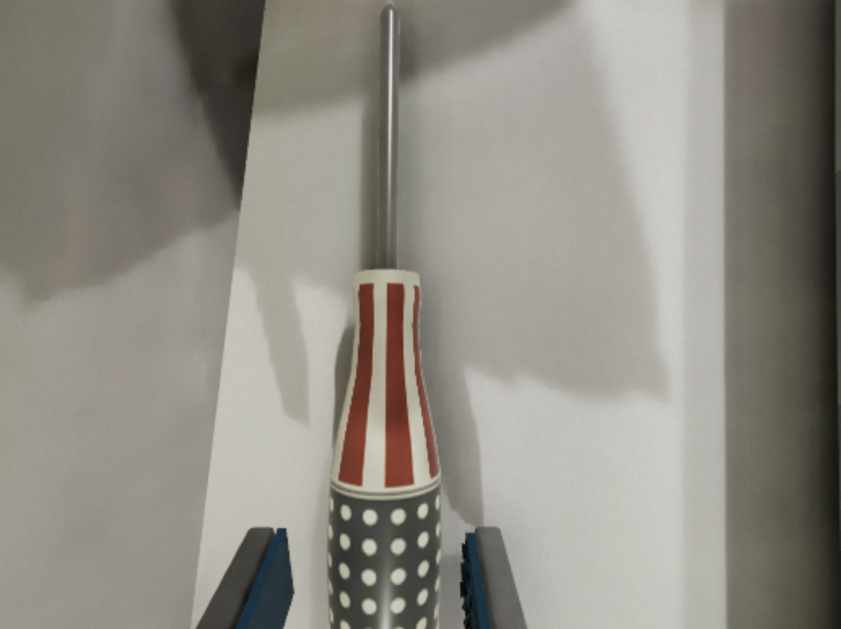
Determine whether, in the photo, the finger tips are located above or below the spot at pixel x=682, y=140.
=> The finger tips appear below the spot at pixel x=682, y=140 in the photo.
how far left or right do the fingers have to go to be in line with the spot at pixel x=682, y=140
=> Relative to the jaws, the side-to-side position of the spot at pixel x=682, y=140 is 7.3 cm to the right.
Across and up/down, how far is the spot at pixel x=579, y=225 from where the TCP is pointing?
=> Depth aside, aligning with the spot at pixel x=579, y=225 needs a move of 5.2 cm to the right and 7.6 cm up.
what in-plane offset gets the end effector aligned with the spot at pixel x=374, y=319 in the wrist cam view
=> Relative to where the gripper currently aims, the spot at pixel x=374, y=319 lies 0.1 cm to the left and 5.4 cm up.
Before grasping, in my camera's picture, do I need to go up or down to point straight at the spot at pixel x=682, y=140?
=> The gripper, to aim squarely at the spot at pixel x=682, y=140, must move in the image up.
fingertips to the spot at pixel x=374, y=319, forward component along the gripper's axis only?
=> Moving straight along its axis, the tool tip reaches the level of the spot at pixel x=374, y=319 after 2.1 cm.
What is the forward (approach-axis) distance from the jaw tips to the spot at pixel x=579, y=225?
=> Moving straight along its axis, the tool tip reaches the level of the spot at pixel x=579, y=225 after 3.2 cm.
